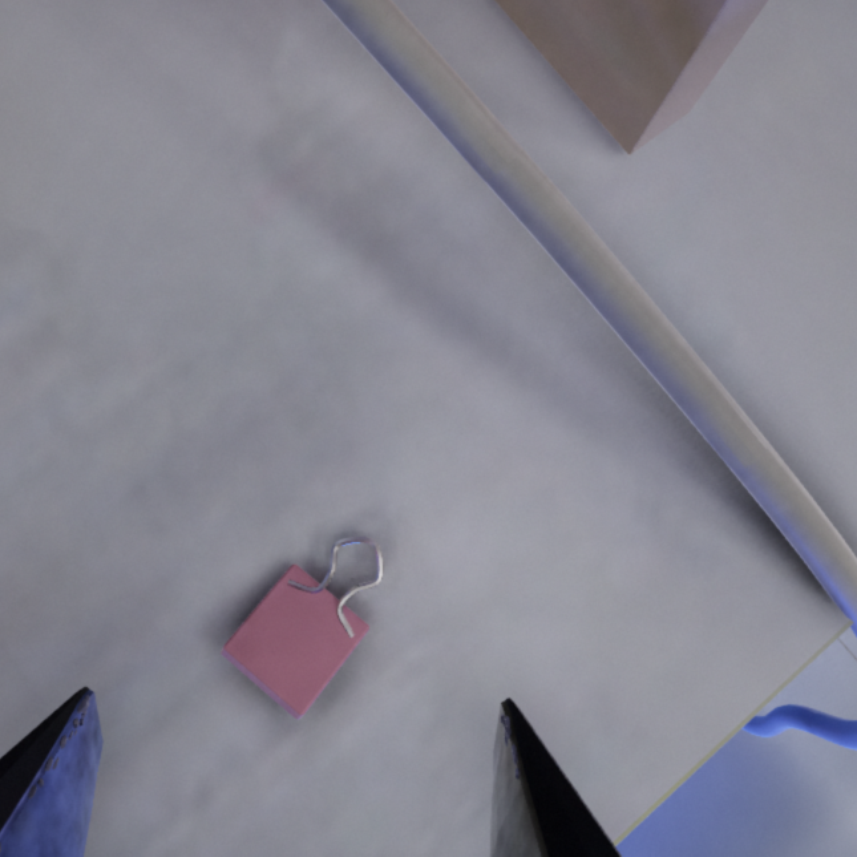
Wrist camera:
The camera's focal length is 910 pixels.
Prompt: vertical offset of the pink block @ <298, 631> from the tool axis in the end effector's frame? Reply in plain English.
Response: The TCP, moving up or down in the gripper frame to center on the pink block @ <298, 631>, needs to go 20 mm down.

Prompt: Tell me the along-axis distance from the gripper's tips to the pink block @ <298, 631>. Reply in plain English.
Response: The along-axis distance from the fingertips to the pink block @ <298, 631> works out to 43 mm.

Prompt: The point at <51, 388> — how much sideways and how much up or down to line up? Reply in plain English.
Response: For the TCP to aim directly at the point at <51, 388>, the required in-plane correction is 51 mm to the left and 11 mm up.

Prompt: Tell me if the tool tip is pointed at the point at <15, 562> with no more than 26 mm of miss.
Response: No

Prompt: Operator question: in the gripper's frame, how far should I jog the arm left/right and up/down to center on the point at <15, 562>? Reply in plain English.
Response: To line the gripper up with the point at <15, 562> in its own frame, it should move 55 mm to the left and 13 mm down.

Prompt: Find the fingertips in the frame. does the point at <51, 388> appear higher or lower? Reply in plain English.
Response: In the frame, the point at <51, 388> appears higher than the fingertips.

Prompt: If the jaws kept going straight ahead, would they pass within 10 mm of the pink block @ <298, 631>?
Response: No

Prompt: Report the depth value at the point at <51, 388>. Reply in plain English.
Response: The point at <51, 388> appears at a camera distance of 162 mm.

